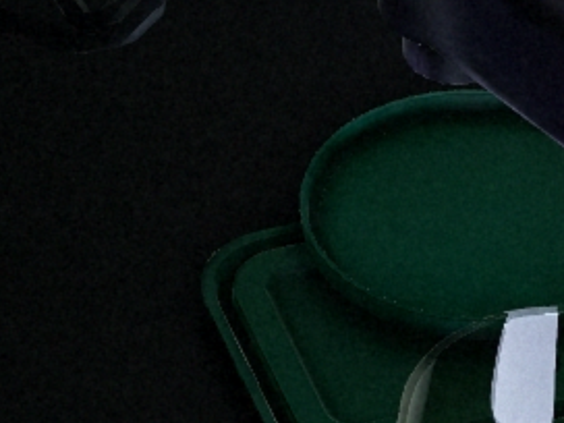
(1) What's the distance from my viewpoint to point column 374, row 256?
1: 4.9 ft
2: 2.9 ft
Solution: 1
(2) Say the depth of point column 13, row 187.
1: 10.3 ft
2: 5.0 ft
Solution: 2
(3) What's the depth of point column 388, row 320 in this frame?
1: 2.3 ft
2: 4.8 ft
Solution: 2
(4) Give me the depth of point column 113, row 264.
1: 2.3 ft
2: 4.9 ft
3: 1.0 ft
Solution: 2
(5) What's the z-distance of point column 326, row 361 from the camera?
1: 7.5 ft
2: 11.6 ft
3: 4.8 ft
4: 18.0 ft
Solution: 3
